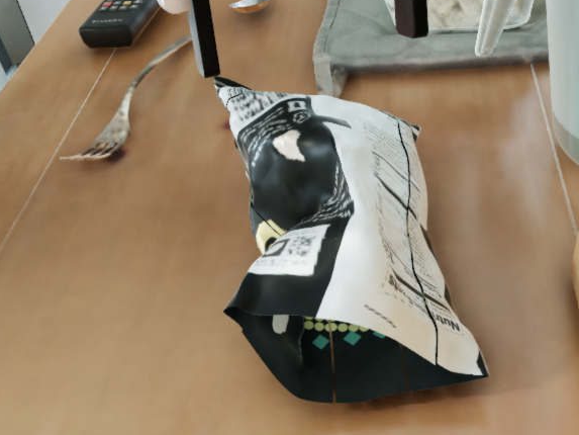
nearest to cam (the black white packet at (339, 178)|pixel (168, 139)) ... The black white packet at (339, 178)
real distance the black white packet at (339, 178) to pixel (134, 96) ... 27.2 centimeters
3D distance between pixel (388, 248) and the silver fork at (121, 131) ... 25.9 centimeters
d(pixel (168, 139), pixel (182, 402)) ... 21.2 centimeters
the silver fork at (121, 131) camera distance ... 50.2 centimeters
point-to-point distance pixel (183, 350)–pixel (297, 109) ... 12.2 centimeters
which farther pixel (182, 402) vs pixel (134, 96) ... Pixel (134, 96)
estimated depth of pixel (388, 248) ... 30.3 centimeters
